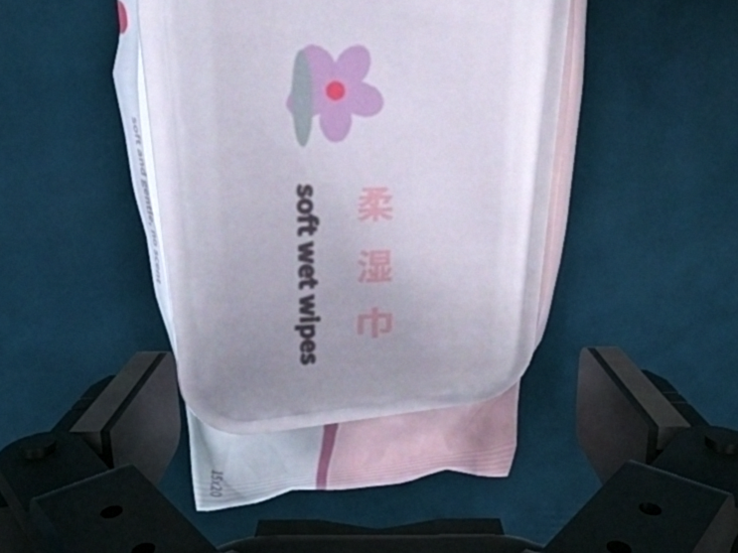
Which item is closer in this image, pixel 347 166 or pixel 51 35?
pixel 347 166

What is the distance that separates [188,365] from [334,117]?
5.3cm

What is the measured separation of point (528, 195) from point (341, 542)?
74mm

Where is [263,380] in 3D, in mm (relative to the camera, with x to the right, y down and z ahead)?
(-20, 20, 134)

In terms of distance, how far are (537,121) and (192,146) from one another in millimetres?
61

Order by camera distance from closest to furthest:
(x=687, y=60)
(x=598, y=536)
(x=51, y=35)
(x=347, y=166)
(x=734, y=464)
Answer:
(x=598, y=536), (x=734, y=464), (x=347, y=166), (x=51, y=35), (x=687, y=60)

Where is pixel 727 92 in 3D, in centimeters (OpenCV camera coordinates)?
(9.8, -5.0, 19.2)

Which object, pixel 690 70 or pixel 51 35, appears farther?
pixel 690 70

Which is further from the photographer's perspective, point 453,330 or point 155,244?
point 155,244

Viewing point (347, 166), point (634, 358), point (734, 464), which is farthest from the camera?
point (634, 358)

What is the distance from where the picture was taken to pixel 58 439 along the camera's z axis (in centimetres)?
10.9

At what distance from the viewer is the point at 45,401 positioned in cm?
18.4

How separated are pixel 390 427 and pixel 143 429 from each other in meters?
0.06

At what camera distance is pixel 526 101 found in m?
0.13

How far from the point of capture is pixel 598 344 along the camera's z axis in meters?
0.21

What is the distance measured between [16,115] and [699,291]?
7.51 inches

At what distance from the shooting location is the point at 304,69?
0.383 feet

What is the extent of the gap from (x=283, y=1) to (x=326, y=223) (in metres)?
0.04

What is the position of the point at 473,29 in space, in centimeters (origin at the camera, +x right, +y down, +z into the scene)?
(1.8, -4.2, 12.0)

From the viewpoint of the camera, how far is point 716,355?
220 millimetres

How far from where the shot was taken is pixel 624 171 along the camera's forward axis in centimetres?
19.4

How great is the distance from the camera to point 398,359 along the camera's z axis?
0.452 ft

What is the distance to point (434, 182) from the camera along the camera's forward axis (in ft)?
0.42
